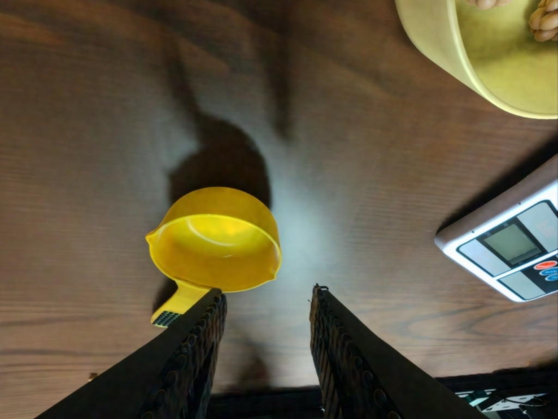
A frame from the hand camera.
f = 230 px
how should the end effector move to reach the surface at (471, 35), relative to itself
Right by 8.8 cm / up by 10.3 cm / forward by 4.5 cm
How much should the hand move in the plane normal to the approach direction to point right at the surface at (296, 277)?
Right by 2.0 cm / down by 5.0 cm
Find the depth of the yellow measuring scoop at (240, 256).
15.2 cm
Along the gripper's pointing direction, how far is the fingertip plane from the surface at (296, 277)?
7.5 cm
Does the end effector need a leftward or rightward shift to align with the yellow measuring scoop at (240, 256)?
Left
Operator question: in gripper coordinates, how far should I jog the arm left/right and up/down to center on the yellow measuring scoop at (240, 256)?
Left by 2.0 cm / down by 1.6 cm
